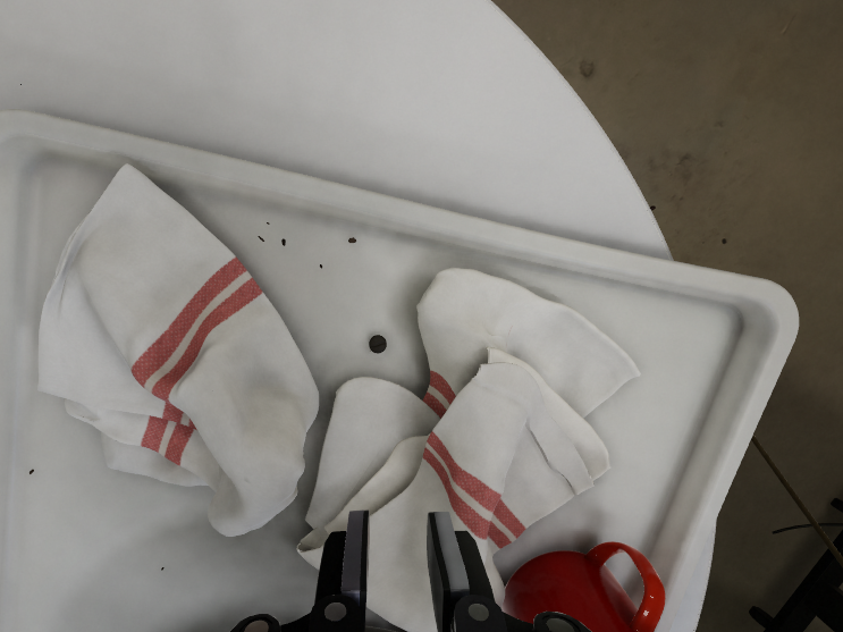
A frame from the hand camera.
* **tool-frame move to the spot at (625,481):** 16 cm right, 6 cm down, 13 cm forward
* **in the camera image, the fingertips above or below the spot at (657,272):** below
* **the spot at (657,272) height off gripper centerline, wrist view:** 8 cm up
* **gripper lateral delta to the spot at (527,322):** 8 cm right
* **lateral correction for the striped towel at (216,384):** 8 cm left
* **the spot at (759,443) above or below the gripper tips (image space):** above
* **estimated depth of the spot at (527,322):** 24 cm
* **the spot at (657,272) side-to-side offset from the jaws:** 14 cm right
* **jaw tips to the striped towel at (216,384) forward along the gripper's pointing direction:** 6 cm
